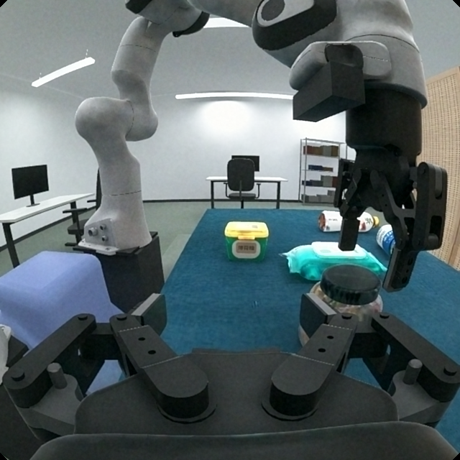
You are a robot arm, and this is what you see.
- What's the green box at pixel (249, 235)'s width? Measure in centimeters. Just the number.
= 8.3
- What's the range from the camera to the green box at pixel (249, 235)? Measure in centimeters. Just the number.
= 44.1
